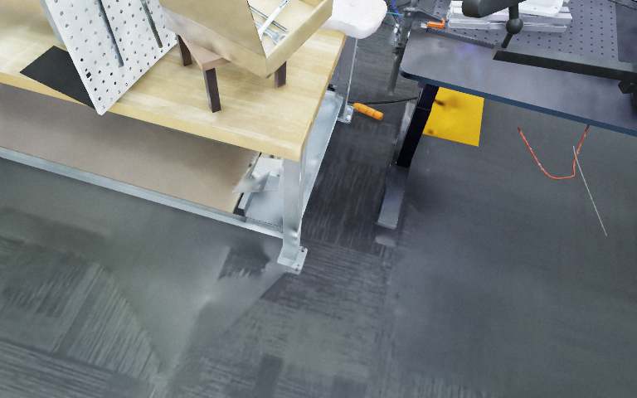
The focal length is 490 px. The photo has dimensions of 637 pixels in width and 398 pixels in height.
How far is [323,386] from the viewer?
4.817 feet

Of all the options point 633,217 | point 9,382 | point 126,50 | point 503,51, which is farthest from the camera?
point 633,217

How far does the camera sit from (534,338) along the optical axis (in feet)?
5.224

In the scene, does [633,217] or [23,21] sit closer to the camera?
[23,21]

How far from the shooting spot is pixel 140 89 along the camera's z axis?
1.074 metres

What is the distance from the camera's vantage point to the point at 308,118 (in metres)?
1.061

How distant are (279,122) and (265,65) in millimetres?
186

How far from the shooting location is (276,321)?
1567mm

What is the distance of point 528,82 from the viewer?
112.6 centimetres

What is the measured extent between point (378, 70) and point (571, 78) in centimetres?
117.4

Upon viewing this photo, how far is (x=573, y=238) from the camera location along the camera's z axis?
1810mm

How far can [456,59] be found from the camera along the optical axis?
1.151 metres

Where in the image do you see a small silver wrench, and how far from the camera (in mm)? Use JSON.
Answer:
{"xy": [274, 12], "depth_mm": 984}

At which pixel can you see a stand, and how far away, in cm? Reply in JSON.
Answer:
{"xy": [208, 69], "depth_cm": 93.7}

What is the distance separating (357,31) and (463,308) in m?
0.970

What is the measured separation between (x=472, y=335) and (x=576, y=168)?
89.0 cm

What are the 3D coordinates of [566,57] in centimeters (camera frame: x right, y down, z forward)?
(38.4, -21.9, 75.5)

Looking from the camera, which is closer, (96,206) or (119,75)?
(119,75)

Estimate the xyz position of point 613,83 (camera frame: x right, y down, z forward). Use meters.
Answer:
(0.692, -0.271, 1.144)
